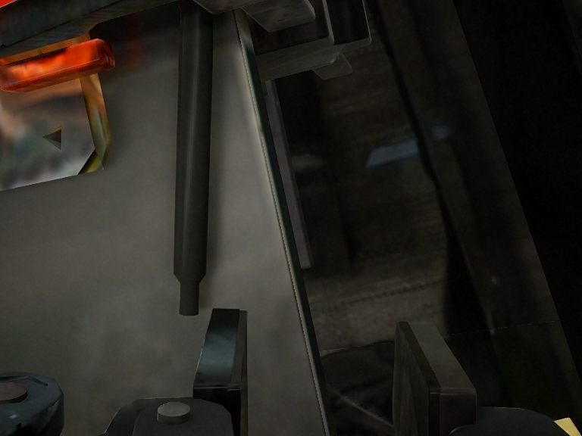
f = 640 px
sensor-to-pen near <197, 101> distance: 19 centimetres.
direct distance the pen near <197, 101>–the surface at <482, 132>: 88 centimetres.
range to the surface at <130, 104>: 20 centimetres.
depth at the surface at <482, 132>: 100 centimetres.
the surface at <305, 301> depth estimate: 22 centimetres.
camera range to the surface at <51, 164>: 20 centimetres.
